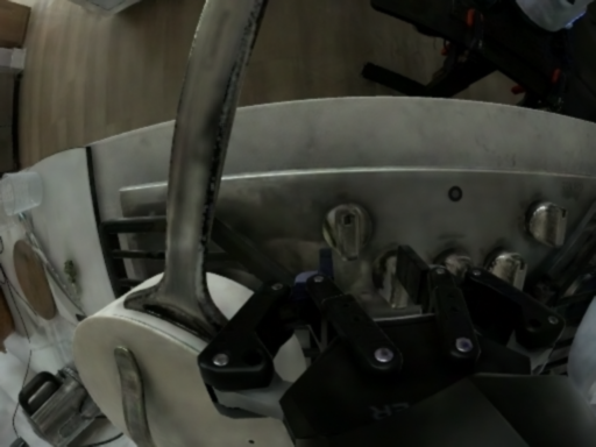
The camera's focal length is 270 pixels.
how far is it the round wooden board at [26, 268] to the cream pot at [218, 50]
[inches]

25.3

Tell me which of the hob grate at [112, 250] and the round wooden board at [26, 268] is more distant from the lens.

round wooden board

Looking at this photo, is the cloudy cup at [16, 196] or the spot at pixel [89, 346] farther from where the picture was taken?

cloudy cup at [16, 196]

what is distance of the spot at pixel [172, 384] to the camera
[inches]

5.5

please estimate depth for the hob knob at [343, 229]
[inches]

8.4

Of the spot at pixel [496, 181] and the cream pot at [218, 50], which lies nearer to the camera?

cream pot at [218, 50]

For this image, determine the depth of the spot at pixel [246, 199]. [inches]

10.5

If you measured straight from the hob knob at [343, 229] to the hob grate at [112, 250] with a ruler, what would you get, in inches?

10.1

